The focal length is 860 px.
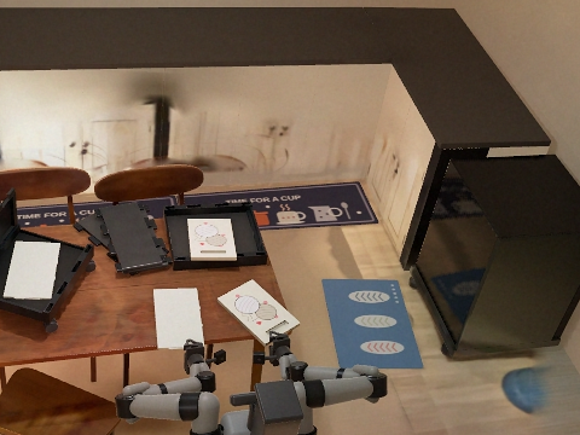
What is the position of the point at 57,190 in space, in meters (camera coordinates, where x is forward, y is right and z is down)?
(3.543, -0.965, -0.113)

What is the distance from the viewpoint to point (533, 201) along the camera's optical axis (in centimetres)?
392.5

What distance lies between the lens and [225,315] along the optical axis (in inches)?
125.68

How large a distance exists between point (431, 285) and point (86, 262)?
1898mm

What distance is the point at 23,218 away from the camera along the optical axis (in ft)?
14.785

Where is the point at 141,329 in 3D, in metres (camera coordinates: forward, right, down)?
(3.087, -0.533, 0.403)

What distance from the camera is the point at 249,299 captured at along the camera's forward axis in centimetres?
325.2

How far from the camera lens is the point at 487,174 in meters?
4.033

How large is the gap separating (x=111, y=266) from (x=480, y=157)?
6.090 ft

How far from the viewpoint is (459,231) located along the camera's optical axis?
4.038 metres

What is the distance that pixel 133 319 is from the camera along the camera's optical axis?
3.116 m

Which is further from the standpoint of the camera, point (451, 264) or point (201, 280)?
point (451, 264)

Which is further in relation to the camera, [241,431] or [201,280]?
[201,280]

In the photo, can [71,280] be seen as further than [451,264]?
No

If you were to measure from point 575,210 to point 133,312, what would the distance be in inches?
80.44

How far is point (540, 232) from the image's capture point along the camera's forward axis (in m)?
3.760

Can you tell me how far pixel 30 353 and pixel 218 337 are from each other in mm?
656

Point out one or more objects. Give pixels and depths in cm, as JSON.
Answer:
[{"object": "chair", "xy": [29, 178], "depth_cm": 349.9}, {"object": "white panel", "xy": [184, 307], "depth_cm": 318.1}, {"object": "blue mat", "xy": [353, 315], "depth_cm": 430.4}]
